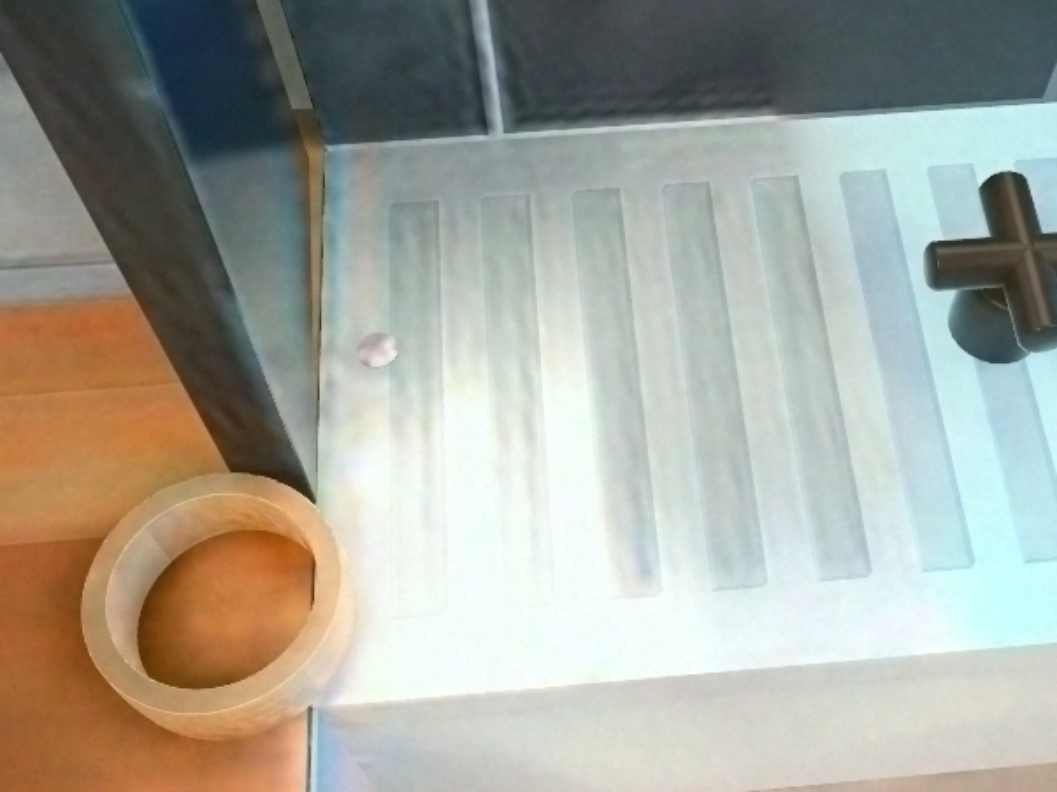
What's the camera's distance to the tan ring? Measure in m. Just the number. 0.214
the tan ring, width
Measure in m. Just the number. 0.041
